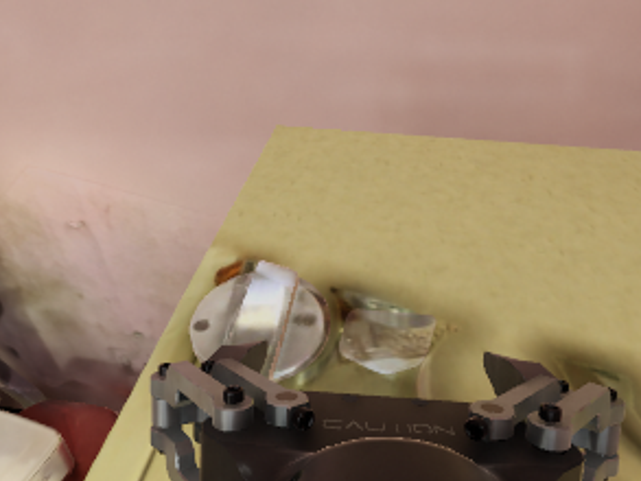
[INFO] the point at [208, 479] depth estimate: 11.3 cm
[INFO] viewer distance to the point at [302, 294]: 30.3 cm
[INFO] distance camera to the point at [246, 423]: 11.6 cm
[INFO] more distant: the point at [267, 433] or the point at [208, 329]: the point at [208, 329]
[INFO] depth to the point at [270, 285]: 28.8 cm
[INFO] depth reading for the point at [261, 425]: 11.9 cm
